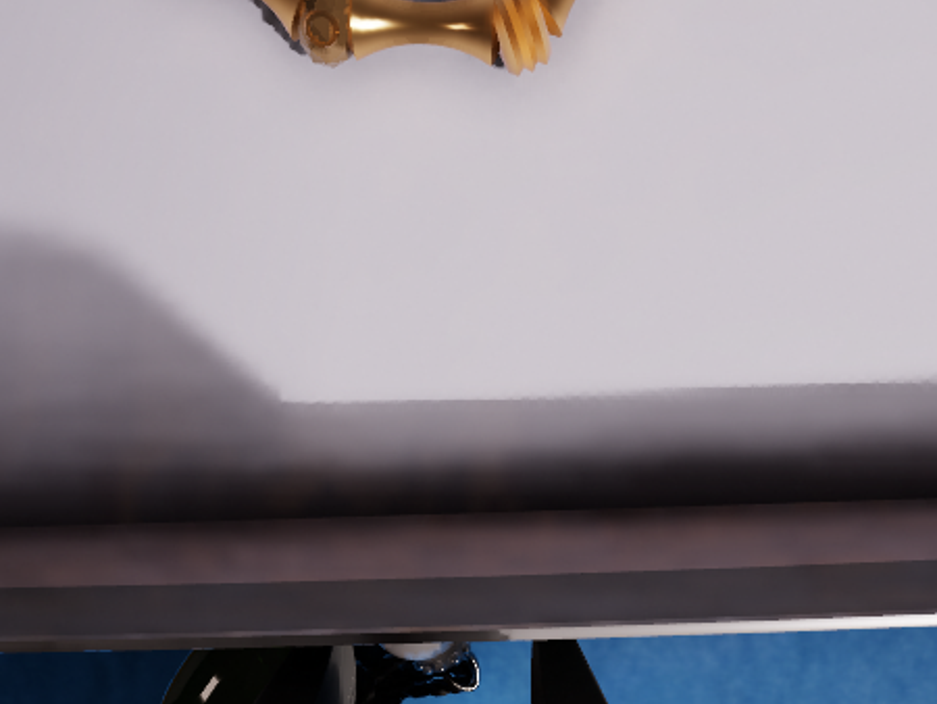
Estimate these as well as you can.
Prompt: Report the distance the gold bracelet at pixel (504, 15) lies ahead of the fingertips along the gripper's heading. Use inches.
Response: 1.3 in

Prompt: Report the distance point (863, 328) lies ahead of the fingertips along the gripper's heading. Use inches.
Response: 1.0 in

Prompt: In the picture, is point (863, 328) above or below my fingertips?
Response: above

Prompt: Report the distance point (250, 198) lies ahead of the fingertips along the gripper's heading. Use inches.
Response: 1.3 in

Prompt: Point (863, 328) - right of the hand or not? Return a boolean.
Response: true

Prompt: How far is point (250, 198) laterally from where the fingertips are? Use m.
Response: left 0.023 m

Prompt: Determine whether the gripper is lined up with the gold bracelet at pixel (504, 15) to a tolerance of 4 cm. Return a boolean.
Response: false

